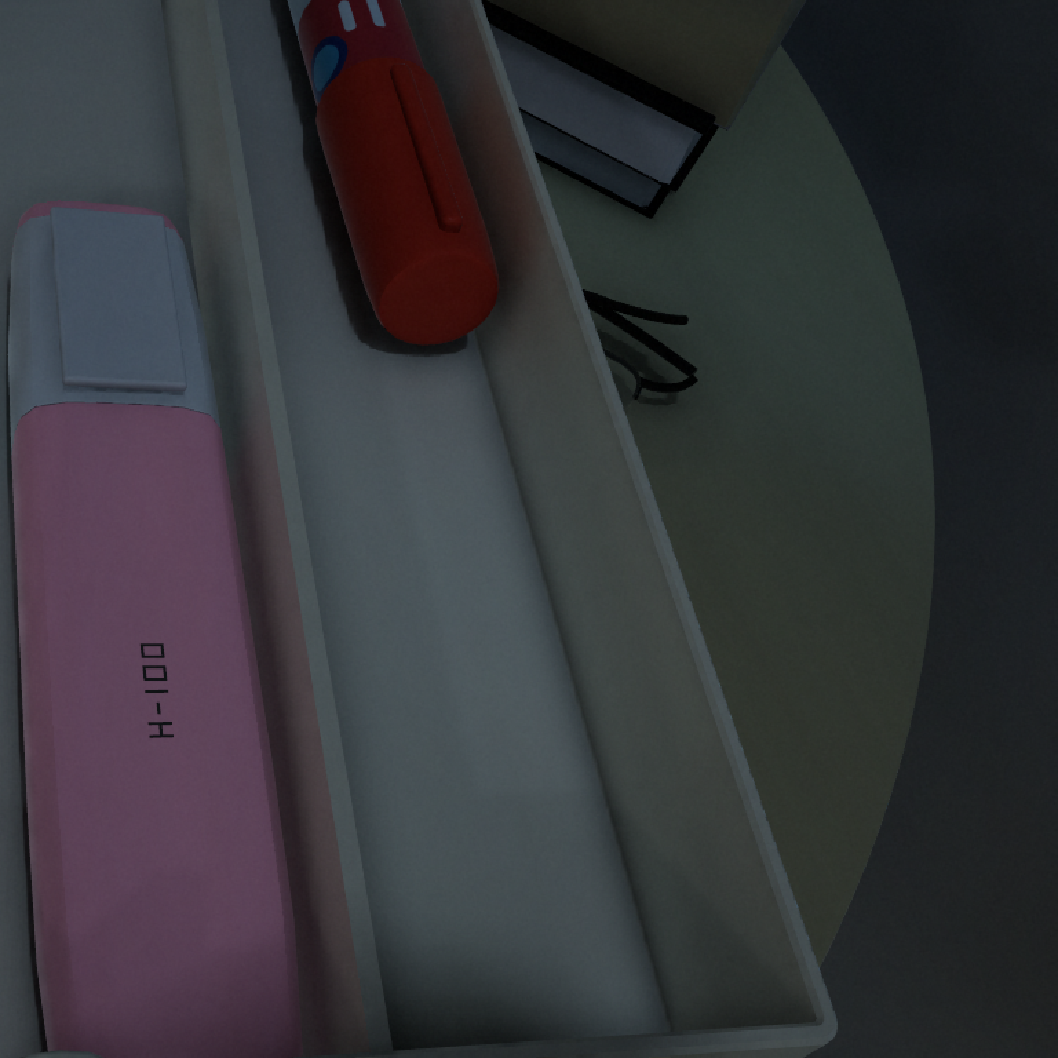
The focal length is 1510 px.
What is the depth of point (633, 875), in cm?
16.3
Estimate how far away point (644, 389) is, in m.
0.437
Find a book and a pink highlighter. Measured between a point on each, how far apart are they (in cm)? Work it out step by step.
Book: at (572, 97), depth: about 46.8 cm
Pink highlighter: at (116, 810), depth: about 13.7 cm
Offset across the image: about 18.3 cm
Depth offset = 46.8 - 13.7 = 33.1 cm
Total distance = sqrt(offset across the image^2 + depth offset^2) = sqrt(18.3^2 + 33.1^2) = 37.8 cm
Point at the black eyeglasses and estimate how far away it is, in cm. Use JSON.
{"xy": [620, 368], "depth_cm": 42.7}
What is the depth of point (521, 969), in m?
0.155
